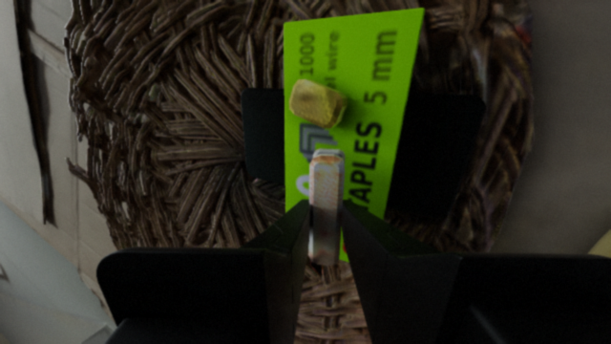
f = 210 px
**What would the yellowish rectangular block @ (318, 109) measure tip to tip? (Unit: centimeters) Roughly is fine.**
About 3 centimeters

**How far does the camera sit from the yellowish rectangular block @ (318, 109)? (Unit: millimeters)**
About 99 millimeters

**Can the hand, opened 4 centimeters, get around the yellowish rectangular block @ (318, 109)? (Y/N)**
Y

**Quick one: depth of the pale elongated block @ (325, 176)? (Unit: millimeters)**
About 91 millimeters

